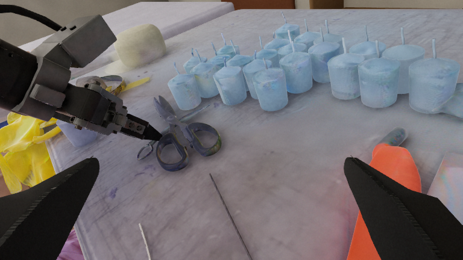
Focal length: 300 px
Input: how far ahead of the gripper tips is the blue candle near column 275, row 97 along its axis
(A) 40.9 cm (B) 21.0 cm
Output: (B) 21.0 cm
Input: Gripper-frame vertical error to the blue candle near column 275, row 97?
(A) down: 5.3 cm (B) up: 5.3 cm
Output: (A) down: 5.3 cm
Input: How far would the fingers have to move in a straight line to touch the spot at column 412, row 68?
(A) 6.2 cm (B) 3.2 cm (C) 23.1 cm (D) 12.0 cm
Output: (C) 23.1 cm
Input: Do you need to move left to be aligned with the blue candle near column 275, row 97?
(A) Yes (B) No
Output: (B) No
